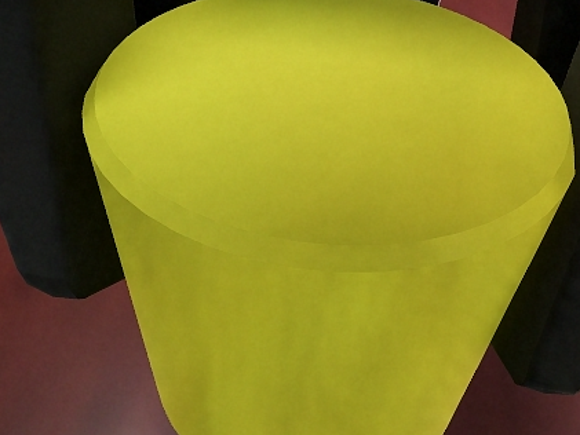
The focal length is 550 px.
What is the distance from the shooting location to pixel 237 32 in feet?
0.10

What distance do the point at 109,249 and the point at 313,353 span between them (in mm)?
16

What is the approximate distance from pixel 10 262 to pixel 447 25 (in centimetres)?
23.0

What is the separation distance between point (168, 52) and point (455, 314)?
0.02 metres

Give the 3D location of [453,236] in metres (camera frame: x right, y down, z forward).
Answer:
(0.006, 0.001, 0.021)

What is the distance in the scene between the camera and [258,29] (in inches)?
1.27

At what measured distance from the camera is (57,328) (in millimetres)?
206

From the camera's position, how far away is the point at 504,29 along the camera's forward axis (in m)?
0.39

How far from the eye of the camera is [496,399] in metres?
0.19

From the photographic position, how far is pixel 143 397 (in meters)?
0.19

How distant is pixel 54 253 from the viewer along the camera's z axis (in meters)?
0.03

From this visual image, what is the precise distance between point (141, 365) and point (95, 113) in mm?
184

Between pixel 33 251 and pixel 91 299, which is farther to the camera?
pixel 91 299

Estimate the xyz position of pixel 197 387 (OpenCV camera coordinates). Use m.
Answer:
(-0.005, 0.009, 0.030)

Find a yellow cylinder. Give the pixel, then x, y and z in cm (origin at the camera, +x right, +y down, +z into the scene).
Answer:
(317, 229), at (0.1, 0.0, 2.1)

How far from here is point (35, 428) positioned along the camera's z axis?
17.9 cm

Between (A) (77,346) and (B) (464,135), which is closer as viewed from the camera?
(B) (464,135)

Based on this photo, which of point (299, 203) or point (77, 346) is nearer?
point (299, 203)
